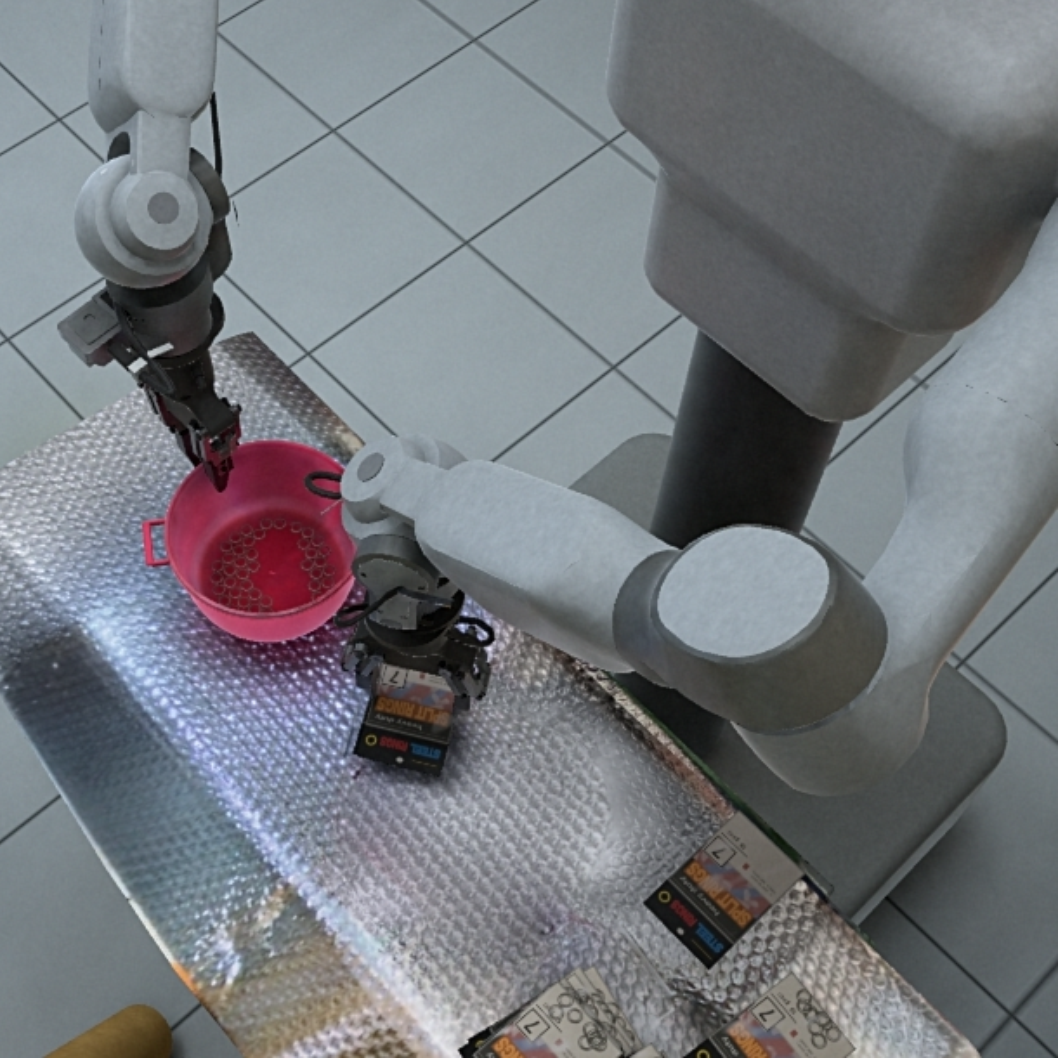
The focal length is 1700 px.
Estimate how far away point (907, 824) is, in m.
1.816
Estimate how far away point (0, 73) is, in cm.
282.3
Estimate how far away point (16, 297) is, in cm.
255.4
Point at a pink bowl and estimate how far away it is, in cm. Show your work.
Pixel: (214, 515)
Opposite edges: (199, 608), (339, 463)
Size in pixels = √((339 - 199)² + (608 - 463)²) = 202 px
Real size ≈ 16.7 cm
Depth = focal length × real size / size in pixels = 1700 × 16.7 / 202 = 140.5 cm
